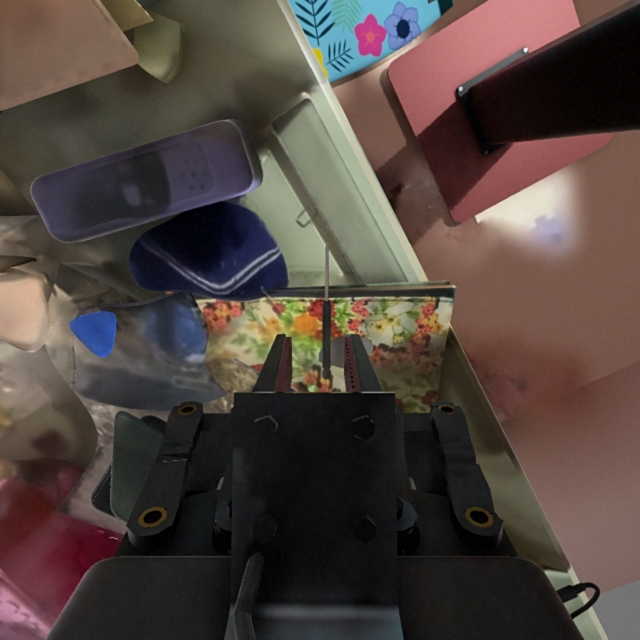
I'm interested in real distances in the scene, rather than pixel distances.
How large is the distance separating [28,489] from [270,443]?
27.2 cm

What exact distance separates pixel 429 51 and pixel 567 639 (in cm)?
129.5

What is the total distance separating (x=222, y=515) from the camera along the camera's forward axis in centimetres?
9.7

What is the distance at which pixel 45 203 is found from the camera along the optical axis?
212 mm

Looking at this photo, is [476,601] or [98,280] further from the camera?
[98,280]

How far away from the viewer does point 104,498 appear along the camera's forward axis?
0.25 m

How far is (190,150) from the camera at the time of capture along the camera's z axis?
204 mm

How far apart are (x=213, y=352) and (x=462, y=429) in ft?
0.53

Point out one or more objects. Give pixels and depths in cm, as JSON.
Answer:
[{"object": "blue plastic pick", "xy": [99, 340], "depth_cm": 23.3}]

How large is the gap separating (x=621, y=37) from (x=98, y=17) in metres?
0.67

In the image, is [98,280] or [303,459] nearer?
[303,459]

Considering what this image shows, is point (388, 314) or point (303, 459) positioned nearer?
point (303, 459)

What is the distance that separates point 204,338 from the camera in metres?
0.24

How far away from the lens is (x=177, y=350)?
23.6 centimetres

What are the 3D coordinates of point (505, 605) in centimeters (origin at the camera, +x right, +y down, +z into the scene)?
(3.2, 4.9, 7.4)

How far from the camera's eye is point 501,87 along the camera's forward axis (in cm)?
92.9

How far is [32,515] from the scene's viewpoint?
0.865 feet

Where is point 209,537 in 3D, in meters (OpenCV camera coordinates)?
(-0.025, 0.049, 0.098)
